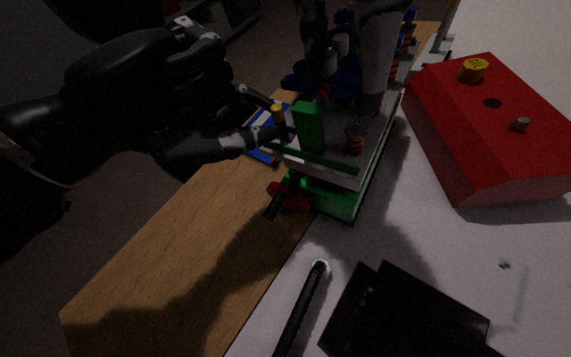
Of the two, the bent black rod located at (296, 319) and the cover located at (452, 102), the one nearest the camera is the bent black rod.
For the spot at pixel (326, 166) versus the spot at pixel (54, 351), closer to the camera is the spot at pixel (326, 166).
The depth of the spot at pixel (429, 266) is 224 mm.
The z-distance from the camera to the spot at pixel (180, 30) is 133 mm.
The cover located at (452, 102) and the bent black rod located at (296, 319) sit about 327 mm from each other.
The range from the camera to the spot at pixel (564, 133) is 198 mm.
The estimated depth of the spot at pixel (70, 105) from the camera is 112 mm.
